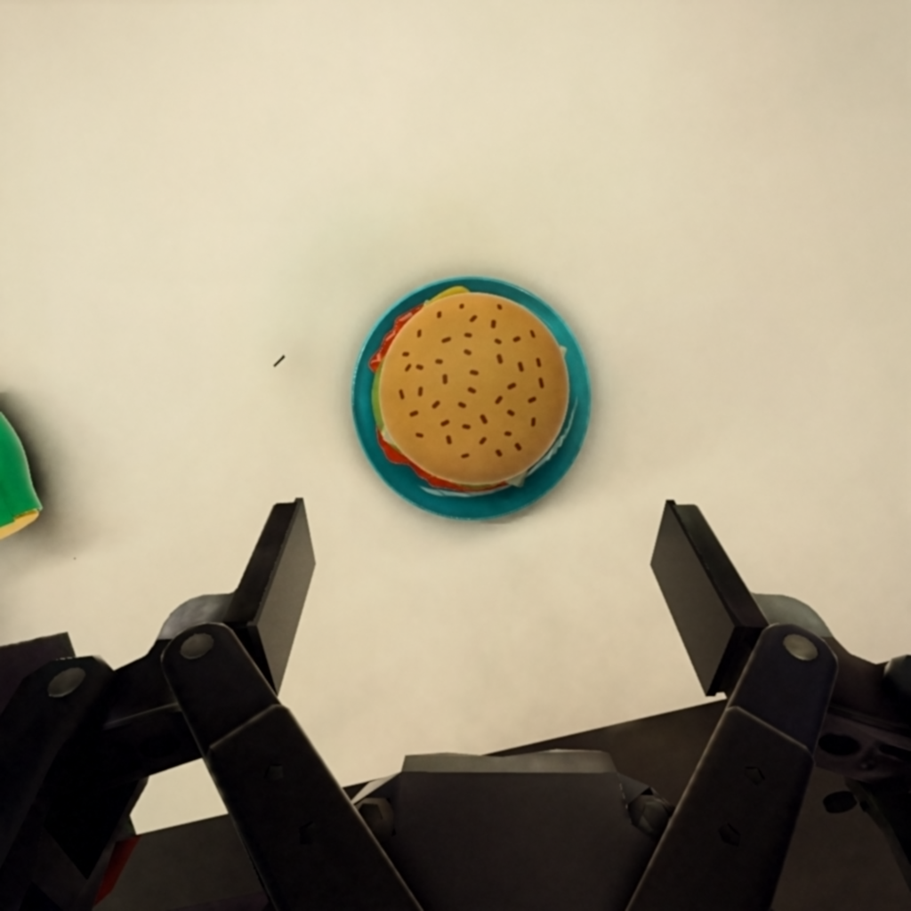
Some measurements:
how much do we shift the wrist sideways to center the fingers on pixel [220, 411]
A: 4.3 inches to the left
B: 4.3 inches to the right
A

Work out how far left or right the toy hamburger @ [470, 362] is from the claw. In inches, please.
0.1 inches to the left.

remaining gripper advance to the toy hamburger @ [470, 362]?
A: 3.2 inches
B: 6.6 inches
C: 1.5 inches
D: 13.7 inches
C

Which is nearer the gripper: pixel [879, 74], or pixel [110, 562]?
A: pixel [110, 562]
B: pixel [879, 74]
A

